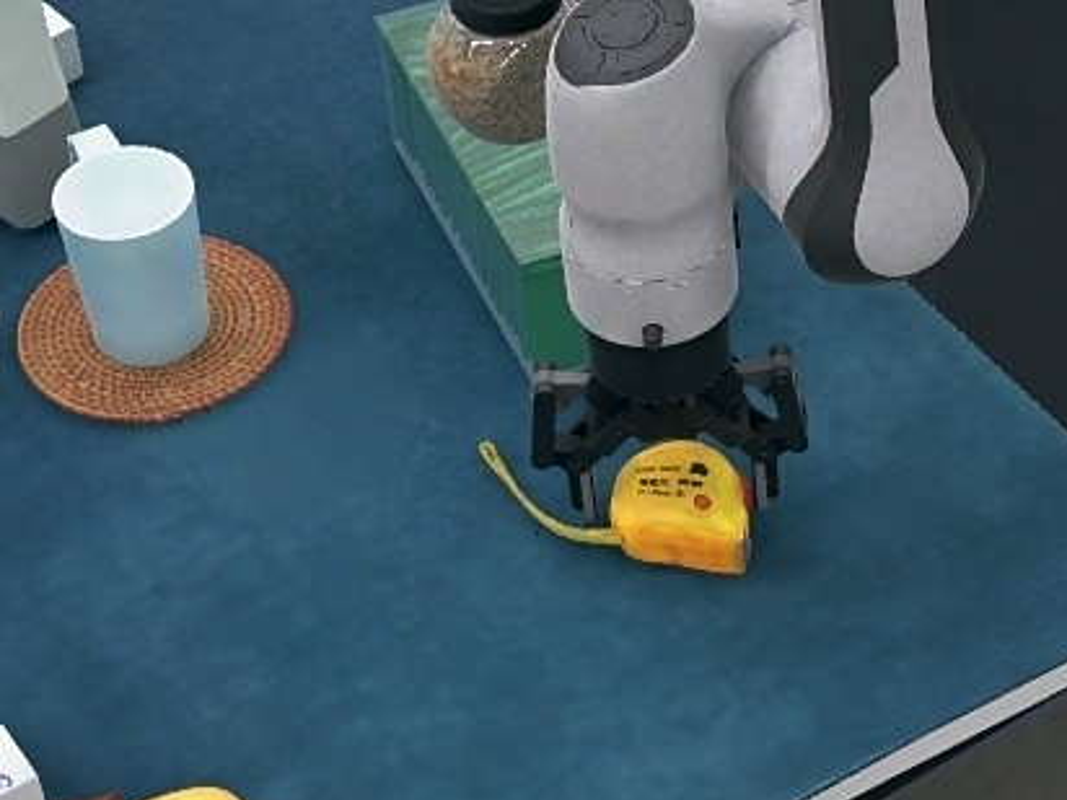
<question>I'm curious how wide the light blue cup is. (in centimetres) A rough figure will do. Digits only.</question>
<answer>7</answer>
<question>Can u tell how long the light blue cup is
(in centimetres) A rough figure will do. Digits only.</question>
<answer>14</answer>
